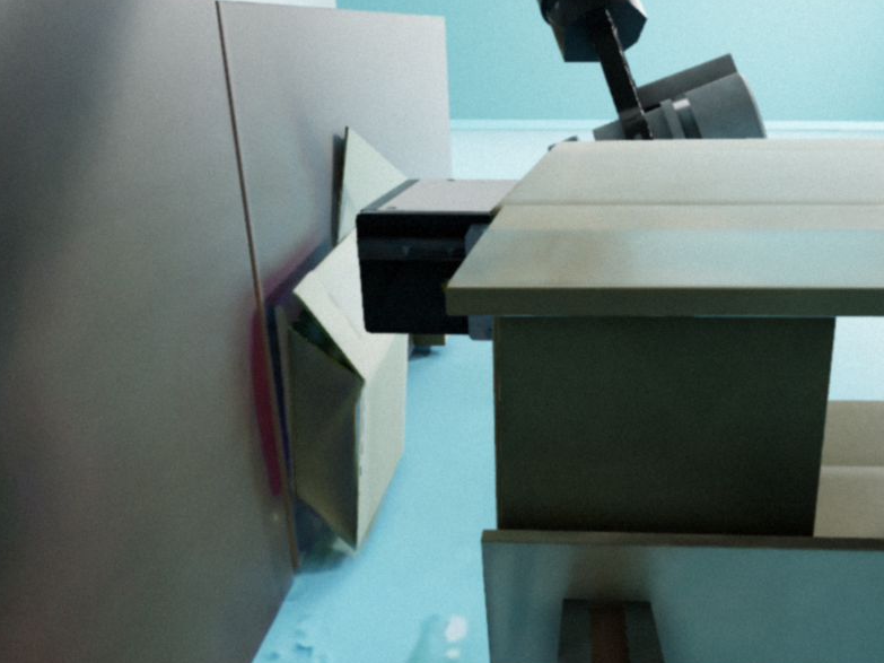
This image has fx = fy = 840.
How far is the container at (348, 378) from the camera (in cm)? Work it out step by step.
Physical span ≈ 25.0 cm
Opposite edges: (348, 232), (348, 544)
Apparent span = 544 - 232 = 312 px
Depth = focal length × physical span / apparent span = 840 × 25.0 / 312 = 67.3 cm
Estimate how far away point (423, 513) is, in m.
0.739
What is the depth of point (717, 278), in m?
0.072
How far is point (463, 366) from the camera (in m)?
1.060
